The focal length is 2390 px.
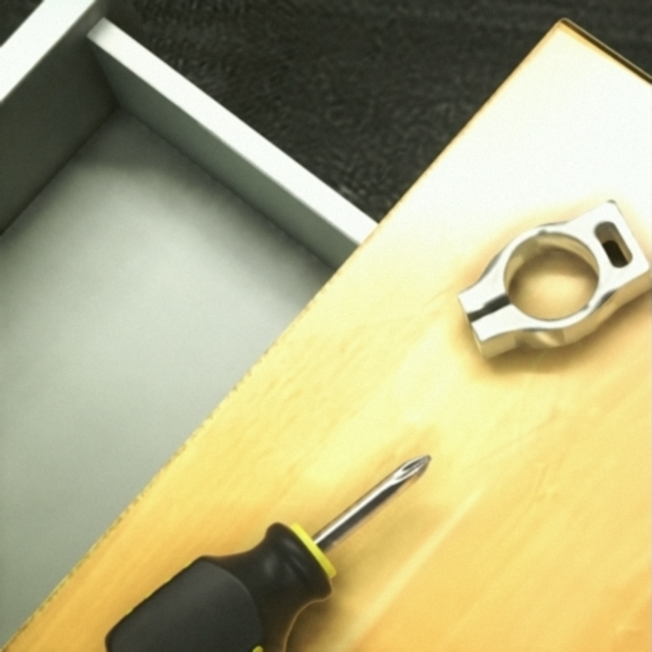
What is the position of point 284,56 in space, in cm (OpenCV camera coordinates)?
(-2.9, -19.0, 168.8)

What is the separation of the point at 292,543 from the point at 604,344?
10.5 cm

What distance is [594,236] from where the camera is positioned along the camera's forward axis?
64.9cm

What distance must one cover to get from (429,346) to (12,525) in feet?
0.896

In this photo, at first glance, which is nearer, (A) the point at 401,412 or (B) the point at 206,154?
(A) the point at 401,412

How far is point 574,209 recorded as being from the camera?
2.192 ft

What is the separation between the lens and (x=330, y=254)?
882 millimetres

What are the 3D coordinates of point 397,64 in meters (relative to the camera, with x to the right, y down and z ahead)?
(0.050, -0.183, 1.674)

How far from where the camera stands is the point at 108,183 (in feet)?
3.033

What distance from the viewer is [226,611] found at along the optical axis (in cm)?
61.2

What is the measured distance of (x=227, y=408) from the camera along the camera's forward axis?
66.2cm

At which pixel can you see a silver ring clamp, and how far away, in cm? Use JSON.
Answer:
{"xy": [615, 290], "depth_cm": 64.3}

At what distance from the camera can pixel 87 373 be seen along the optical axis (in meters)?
0.898

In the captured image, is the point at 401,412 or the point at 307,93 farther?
the point at 307,93

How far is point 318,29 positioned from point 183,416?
2.763 ft

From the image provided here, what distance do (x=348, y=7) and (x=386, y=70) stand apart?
5.8 centimetres

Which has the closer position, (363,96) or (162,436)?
(162,436)

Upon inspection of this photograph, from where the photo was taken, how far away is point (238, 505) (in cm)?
65.2
